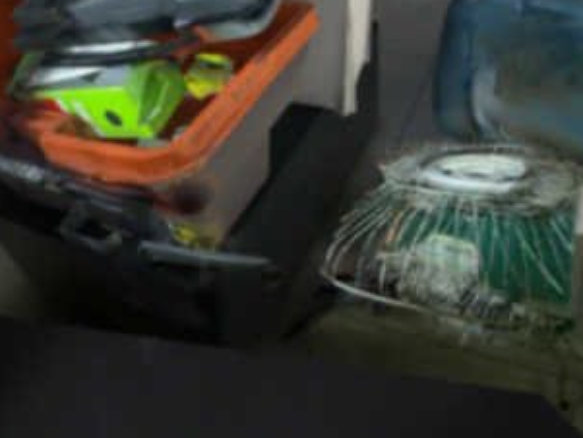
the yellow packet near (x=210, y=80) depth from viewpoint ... 47.6 cm
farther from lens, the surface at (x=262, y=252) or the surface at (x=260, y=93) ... the surface at (x=262, y=252)
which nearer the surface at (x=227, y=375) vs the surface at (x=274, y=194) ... the surface at (x=227, y=375)
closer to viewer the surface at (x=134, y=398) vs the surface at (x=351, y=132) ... the surface at (x=134, y=398)
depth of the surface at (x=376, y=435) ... 41.6 cm
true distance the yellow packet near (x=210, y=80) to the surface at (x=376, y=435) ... 31.6 cm
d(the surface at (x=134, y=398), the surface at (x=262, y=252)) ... 25.7 cm
